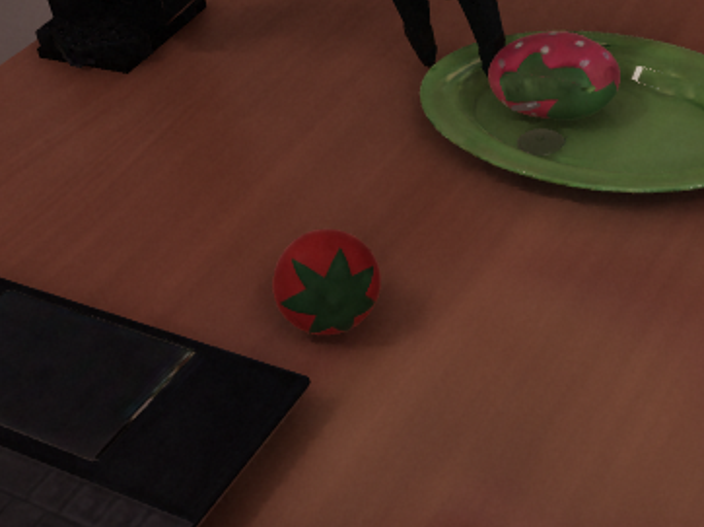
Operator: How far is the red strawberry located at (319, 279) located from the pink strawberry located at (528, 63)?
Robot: 21.4 cm.
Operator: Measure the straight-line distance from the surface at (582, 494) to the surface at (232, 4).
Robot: 52.5 cm.
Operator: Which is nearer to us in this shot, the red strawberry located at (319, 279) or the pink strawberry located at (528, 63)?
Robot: The red strawberry.
